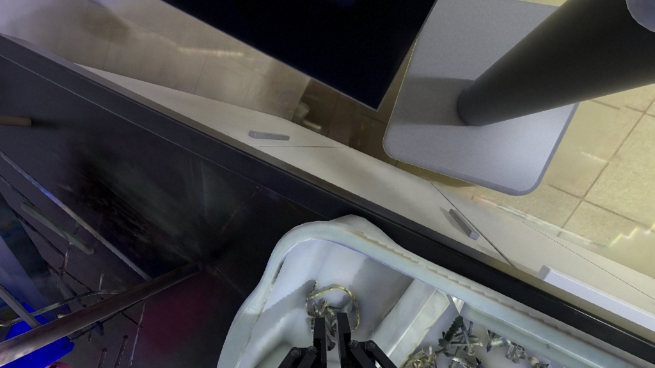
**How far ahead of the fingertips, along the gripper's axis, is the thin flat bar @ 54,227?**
approx. 81 mm

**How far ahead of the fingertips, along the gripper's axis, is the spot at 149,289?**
approx. 39 mm

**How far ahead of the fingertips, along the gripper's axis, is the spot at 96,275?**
approx. 146 mm

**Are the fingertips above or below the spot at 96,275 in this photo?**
below

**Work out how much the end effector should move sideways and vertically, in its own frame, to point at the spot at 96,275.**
left by 296 mm, down by 44 mm

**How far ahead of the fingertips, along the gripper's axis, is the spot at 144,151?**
approx. 123 mm

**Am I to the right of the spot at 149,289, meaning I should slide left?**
yes

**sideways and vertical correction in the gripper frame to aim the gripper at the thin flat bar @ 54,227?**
left by 267 mm, up by 46 mm

